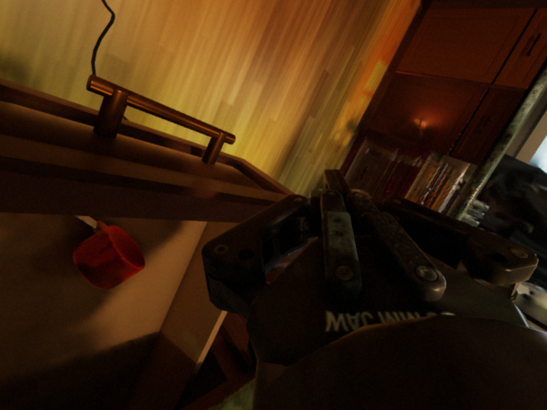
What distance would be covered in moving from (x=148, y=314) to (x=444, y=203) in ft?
4.128

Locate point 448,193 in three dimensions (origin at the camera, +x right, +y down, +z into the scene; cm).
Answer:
(87.2, -6.5, 106.2)

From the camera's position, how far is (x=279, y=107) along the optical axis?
1.207 meters

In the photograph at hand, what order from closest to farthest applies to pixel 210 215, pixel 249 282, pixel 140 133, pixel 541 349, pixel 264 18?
pixel 541 349 < pixel 249 282 < pixel 210 215 < pixel 140 133 < pixel 264 18

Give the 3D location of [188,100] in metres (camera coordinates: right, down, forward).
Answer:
(-0.320, -0.424, 0.923)

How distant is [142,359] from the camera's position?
38.8 cm

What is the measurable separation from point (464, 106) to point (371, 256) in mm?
1712

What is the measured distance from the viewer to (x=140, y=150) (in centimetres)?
16.9

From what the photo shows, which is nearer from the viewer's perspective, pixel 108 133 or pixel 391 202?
pixel 391 202

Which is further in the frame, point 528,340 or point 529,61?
point 529,61

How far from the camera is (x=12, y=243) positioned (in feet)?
0.697

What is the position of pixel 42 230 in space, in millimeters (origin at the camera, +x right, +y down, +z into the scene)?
(-189, 18, 219)

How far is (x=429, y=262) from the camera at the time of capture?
0.243 ft

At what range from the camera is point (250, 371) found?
1.117 ft

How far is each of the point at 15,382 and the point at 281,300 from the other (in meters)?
0.362

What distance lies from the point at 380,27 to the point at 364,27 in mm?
185

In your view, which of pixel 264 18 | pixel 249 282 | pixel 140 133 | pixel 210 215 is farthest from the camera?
pixel 264 18

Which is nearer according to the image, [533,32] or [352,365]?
[352,365]

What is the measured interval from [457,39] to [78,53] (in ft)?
6.255

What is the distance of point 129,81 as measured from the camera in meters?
0.786

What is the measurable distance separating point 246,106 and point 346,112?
856mm

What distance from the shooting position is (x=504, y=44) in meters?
1.107

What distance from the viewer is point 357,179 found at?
1646 mm
